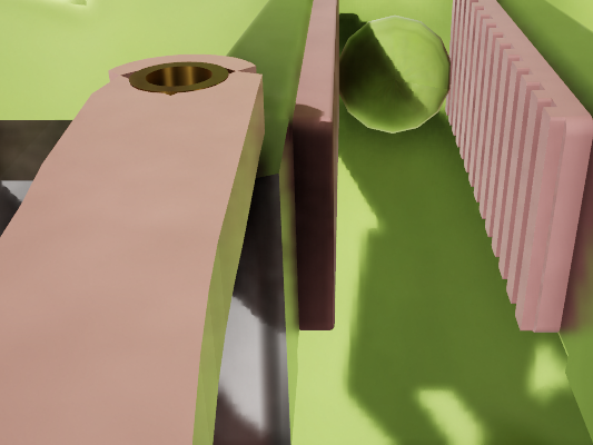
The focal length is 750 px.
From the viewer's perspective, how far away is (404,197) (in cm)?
12.6

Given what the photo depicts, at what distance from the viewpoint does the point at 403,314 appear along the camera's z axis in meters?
0.131

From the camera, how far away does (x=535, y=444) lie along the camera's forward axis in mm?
136

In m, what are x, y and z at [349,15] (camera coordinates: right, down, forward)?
(0.008, -0.033, 0.118)

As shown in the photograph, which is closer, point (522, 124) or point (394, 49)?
point (522, 124)

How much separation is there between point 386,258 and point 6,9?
0.075 m

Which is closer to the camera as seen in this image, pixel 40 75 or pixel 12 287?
pixel 12 287

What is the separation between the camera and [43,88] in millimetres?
125

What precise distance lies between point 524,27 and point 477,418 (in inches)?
3.25

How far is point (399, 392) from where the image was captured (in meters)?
0.136

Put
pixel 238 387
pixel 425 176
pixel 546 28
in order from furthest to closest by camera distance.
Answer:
1. pixel 425 176
2. pixel 546 28
3. pixel 238 387

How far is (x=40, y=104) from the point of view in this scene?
4.96 inches

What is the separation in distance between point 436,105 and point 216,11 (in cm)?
3.9

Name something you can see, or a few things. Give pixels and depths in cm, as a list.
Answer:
- small green disc [383, 82]: 10.4 cm

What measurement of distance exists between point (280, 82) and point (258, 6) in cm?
6.3

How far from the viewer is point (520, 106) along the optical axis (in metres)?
0.064

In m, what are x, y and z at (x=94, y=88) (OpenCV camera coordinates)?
(-0.033, -0.022, 0.124)

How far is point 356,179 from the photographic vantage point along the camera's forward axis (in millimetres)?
125
